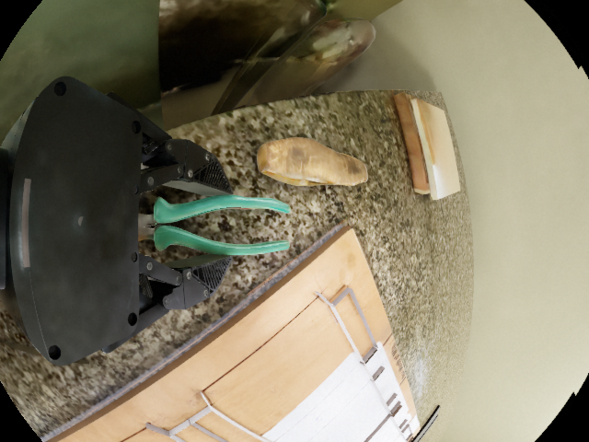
the brown lumpy block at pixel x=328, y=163 forward separation from fingertips along the approach axis: 54 millimetres
fingertips to the spot at pixel x=291, y=319: 125 millimetres
the spot at pixel x=294, y=98 fingertip range: 177 millimetres
the brown lumpy block L/R of the fingertips: Right
the spot at pixel x=228, y=135 distance along gripper axis: 16 millimetres
